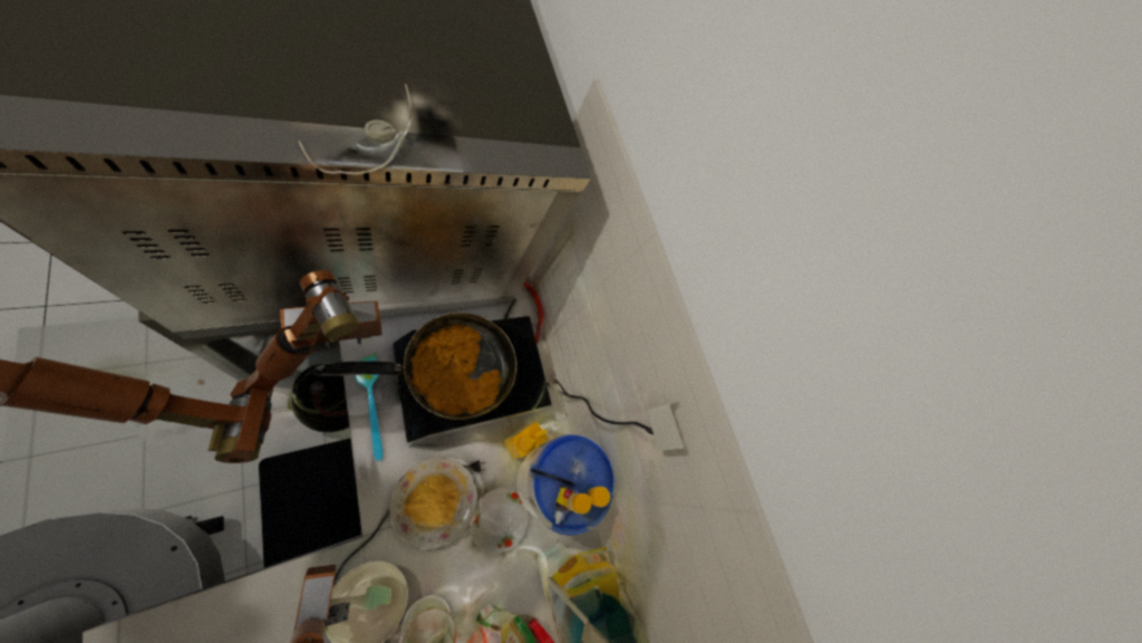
Q: Hey, how wide's the white floral bowl at pixel (509,516)?
A: 14.6 centimeters
Q: distance camera the frying pan
A: 101.6 centimeters
